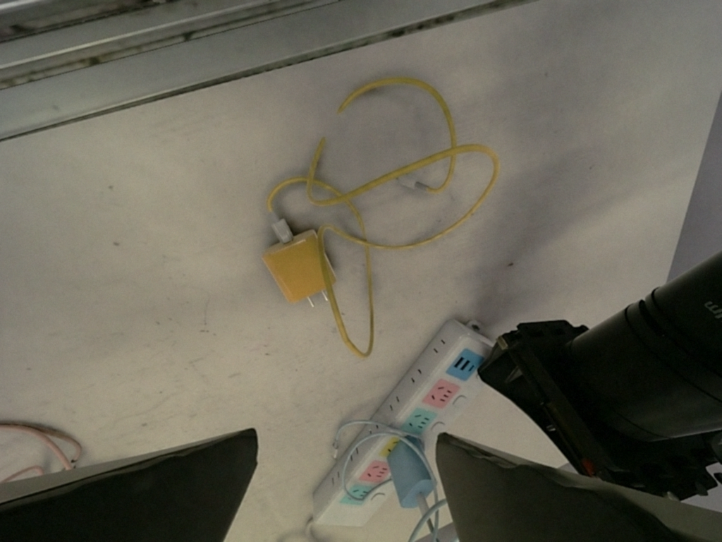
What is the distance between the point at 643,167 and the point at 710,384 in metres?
0.270

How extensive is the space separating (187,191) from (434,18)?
0.229 m

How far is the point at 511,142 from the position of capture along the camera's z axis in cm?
19.8

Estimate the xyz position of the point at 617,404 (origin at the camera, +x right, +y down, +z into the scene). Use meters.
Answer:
(0.134, 0.069, 0.117)

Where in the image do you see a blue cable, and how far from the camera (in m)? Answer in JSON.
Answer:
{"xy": [433, 509], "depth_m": 0.155}

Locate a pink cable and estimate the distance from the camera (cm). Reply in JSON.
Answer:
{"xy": [49, 442], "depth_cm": 18.7}

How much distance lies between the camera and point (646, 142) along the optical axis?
231mm

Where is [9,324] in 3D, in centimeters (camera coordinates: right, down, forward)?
(-25.1, 3.8, 16.1)

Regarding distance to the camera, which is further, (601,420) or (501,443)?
(501,443)

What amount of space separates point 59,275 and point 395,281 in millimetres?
252

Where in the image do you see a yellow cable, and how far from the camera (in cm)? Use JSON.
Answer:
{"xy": [411, 182], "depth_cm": 17.1}

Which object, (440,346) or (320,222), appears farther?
(440,346)

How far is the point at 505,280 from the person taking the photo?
25.1cm

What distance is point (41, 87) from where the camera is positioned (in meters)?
0.137

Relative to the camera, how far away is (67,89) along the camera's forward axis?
0.458ft

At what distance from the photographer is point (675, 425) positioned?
10.6cm

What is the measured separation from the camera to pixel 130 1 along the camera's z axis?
0.455 feet

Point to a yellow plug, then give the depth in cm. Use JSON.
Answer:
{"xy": [297, 276], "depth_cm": 16.8}

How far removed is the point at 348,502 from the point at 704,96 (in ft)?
1.920

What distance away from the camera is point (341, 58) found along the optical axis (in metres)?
0.152

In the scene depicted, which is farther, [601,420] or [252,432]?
[601,420]
